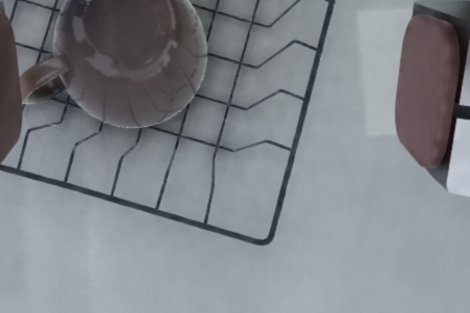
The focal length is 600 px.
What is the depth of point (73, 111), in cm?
42.8
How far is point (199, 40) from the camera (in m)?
0.389
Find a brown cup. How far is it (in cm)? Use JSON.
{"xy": [141, 51], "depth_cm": 35.1}
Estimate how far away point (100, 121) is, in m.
0.428
